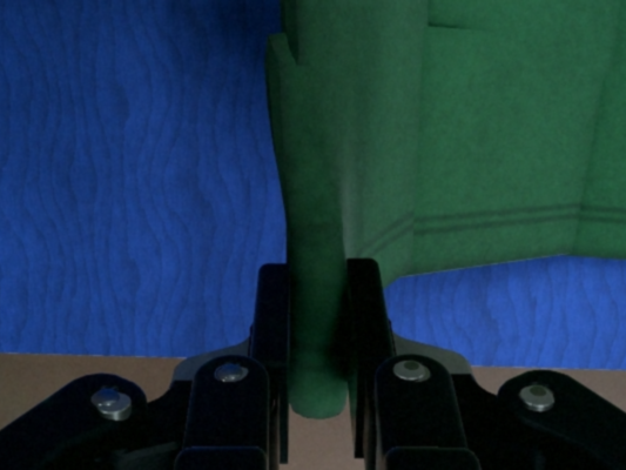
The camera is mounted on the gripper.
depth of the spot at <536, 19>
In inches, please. 10.1 inches
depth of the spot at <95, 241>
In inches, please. 11.8 inches
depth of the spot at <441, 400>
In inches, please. 4.7 inches
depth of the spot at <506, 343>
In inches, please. 12.4 inches
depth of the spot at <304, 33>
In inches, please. 6.9 inches
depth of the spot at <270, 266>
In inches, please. 6.4 inches
